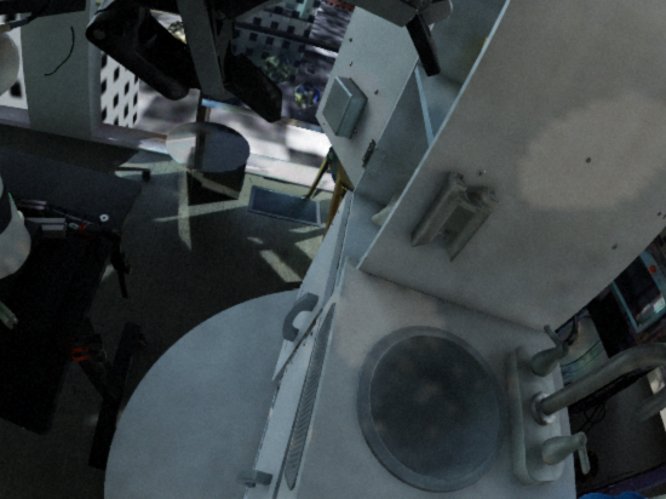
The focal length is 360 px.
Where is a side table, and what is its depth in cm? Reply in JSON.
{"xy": [222, 164], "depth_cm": 171.1}
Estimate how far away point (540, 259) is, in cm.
31.0
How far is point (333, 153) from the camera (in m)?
2.016
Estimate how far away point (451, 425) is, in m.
0.308
